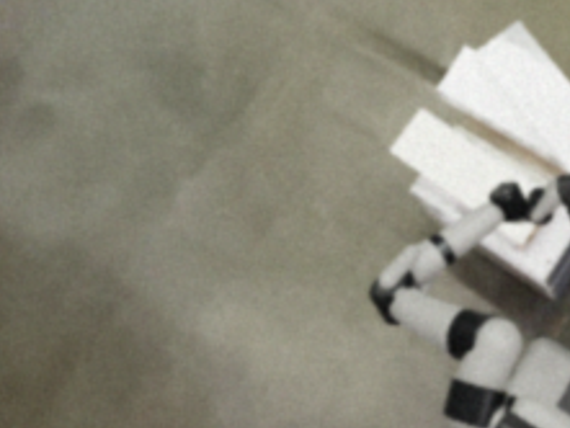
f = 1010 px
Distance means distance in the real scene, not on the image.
Q: Distance between pixel (192, 354) and pixel (91, 140) please
Roughly is fine.
A: It's about 76 cm.
Q: Pixel (179, 413) and pixel (130, 398): distance? Roughly is fine.
A: 16 cm
Q: Kindly provide the distance between pixel (109, 192) and pixel (73, 171). Roughly is fine.
A: It's about 15 cm.
Q: Say the depth of pixel (179, 413). Roughly is fine.
A: Somewhere near 299 cm.
Q: Looking at this photo, what's the depth of pixel (91, 140)? Roughly is fine.
A: Looks like 327 cm.
